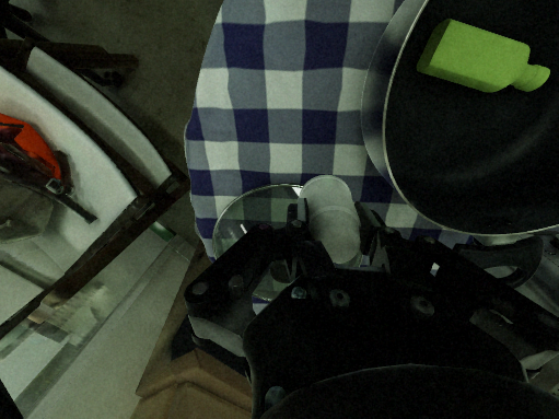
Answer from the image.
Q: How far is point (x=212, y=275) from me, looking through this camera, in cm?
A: It's 8.7 centimetres away.
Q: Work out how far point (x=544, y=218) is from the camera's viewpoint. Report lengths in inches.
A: Roughly 8.3 inches.
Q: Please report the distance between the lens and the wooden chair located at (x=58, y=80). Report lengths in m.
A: I'd estimate 0.558 metres.
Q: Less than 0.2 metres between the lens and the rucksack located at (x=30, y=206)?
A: nope
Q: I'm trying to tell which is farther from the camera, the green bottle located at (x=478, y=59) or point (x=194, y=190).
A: Probably point (x=194, y=190).
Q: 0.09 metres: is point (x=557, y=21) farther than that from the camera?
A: yep
